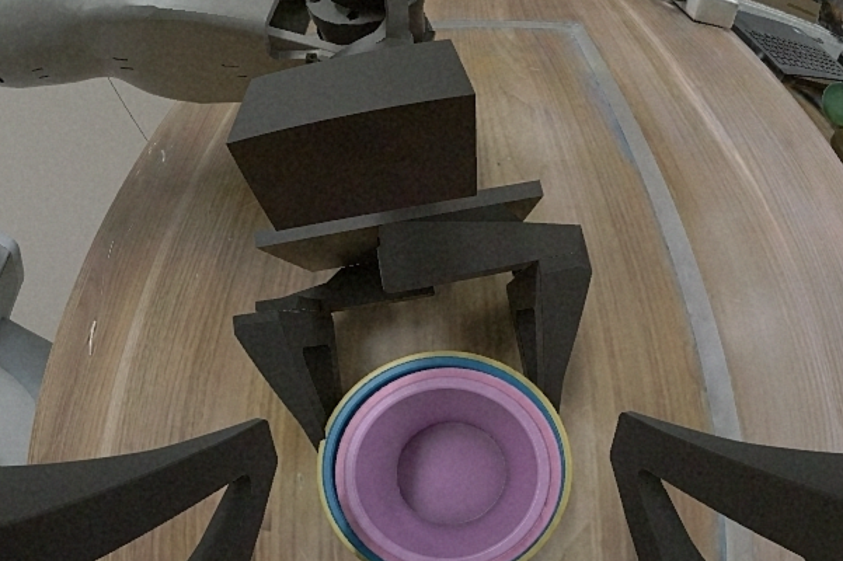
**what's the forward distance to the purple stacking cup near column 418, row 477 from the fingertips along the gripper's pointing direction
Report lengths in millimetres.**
That'd be 50 mm.

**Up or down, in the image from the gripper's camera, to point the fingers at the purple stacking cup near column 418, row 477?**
The answer is down.

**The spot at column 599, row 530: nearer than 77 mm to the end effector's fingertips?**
No

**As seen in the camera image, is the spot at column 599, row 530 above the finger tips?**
No.

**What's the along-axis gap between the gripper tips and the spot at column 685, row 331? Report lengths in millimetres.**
That'd be 102 mm.

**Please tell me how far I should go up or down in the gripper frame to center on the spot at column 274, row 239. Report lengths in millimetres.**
Looks like 38 mm up.

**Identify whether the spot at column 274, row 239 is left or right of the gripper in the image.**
The answer is left.

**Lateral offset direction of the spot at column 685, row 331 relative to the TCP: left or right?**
Looks like right.

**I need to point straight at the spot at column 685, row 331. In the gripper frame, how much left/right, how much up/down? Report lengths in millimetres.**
Shift 134 mm right and 24 mm down.

